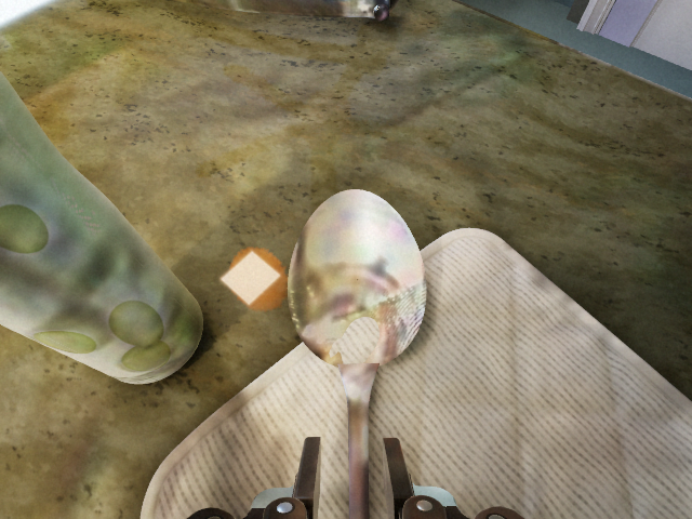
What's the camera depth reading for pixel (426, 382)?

7.6 inches

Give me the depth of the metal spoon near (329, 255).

8.5 inches

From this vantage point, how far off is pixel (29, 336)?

5.5 inches

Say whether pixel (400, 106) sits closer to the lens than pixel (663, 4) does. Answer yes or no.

yes

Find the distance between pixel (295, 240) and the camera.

9.5 inches

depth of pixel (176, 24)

13.9 inches

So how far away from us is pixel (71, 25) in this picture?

14.1 inches

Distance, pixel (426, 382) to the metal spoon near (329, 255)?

3.1 inches

